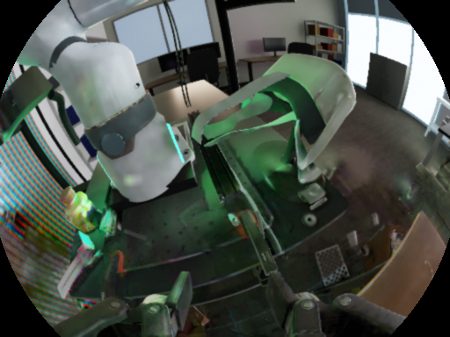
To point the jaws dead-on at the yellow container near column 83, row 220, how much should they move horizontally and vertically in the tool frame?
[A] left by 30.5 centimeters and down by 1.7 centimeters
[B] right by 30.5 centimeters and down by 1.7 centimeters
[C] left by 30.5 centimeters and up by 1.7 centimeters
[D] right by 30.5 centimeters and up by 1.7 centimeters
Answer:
[A] left by 30.5 centimeters and down by 1.7 centimeters
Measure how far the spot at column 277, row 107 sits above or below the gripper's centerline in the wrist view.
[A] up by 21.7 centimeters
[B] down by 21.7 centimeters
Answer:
[A] up by 21.7 centimeters
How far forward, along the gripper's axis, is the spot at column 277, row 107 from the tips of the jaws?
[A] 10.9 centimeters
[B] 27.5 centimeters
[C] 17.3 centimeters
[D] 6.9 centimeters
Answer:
[C] 17.3 centimeters
